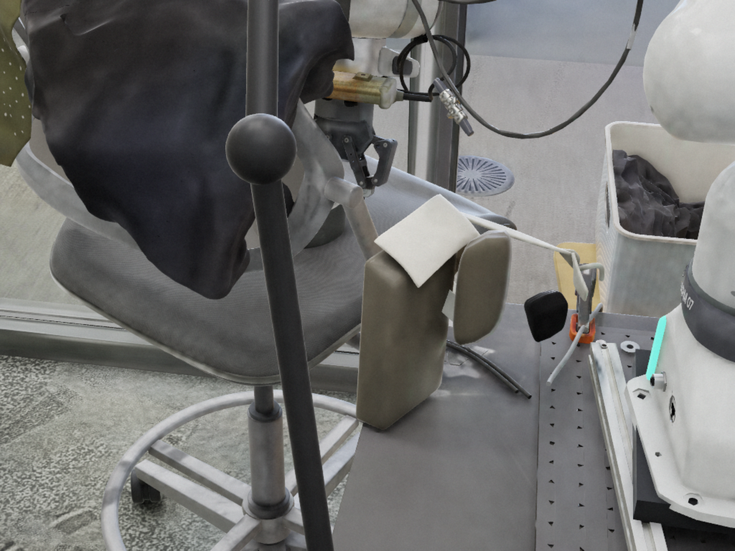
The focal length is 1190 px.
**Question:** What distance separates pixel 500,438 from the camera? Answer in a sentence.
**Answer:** The estimated depth of pixel 500,438 from the camera is 111.3 cm.

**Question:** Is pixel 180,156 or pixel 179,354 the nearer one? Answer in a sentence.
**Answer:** Between pixel 180,156 and pixel 179,354, the one more in the foreground is pixel 180,156.

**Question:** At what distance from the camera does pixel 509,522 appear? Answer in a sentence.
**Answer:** Pixel 509,522 has a depth from the camera of 102.4 cm.

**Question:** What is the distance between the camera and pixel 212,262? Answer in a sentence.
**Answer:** Pixel 212,262 is at a depth of 108.1 cm.

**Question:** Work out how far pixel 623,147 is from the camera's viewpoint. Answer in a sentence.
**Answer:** In this image, the depth of pixel 623,147 is roughly 163.5 cm.

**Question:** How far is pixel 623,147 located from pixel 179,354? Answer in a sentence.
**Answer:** distance from pixel 623,147 to pixel 179,354 is roughly 67.8 cm

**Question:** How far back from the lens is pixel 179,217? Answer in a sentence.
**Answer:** Seen from the camera, pixel 179,217 lies at a depth of 108.5 cm.

